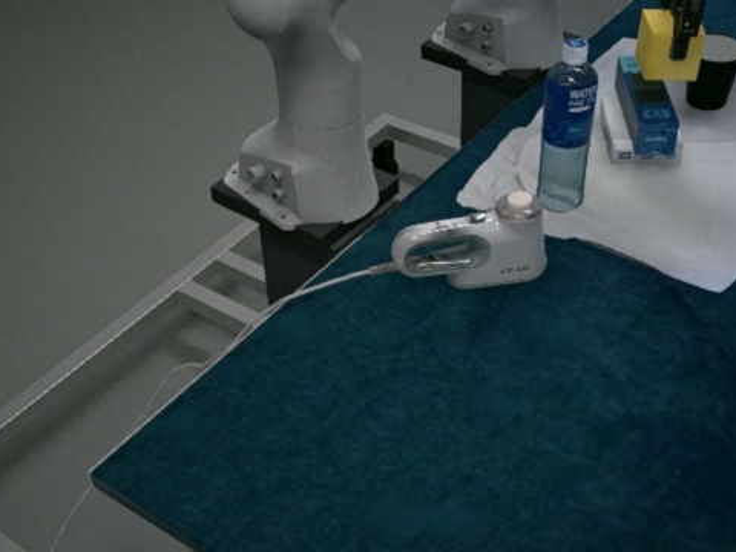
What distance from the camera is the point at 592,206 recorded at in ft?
4.977

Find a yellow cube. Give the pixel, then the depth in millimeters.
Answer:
[657, 68], 1495 millimeters

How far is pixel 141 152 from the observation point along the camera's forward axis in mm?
2995

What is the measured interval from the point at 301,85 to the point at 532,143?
1.359ft

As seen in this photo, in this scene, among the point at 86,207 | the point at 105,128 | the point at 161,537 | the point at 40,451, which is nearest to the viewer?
the point at 161,537

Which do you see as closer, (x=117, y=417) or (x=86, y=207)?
(x=117, y=417)

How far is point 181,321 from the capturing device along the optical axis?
2.464m

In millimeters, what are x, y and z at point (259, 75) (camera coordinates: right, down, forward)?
(-319, -591, 3291)

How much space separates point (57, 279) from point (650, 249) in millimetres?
1579

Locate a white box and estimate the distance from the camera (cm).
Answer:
(614, 128), 159.8 cm

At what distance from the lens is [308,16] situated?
1.272 metres

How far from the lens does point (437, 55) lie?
1845 millimetres

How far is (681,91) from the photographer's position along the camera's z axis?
1.744 m

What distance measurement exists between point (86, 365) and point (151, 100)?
1249mm

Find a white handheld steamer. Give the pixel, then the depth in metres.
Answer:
(480, 261), 1.379 metres

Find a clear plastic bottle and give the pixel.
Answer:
(565,128)

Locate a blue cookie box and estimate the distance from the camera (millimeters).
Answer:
(663, 126), 1512 millimeters

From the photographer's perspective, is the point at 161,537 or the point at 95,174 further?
the point at 95,174

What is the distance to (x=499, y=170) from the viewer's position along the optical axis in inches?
63.06

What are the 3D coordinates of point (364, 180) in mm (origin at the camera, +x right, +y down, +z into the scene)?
(-5, -128, 1489)

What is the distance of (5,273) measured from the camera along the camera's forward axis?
8.581 feet
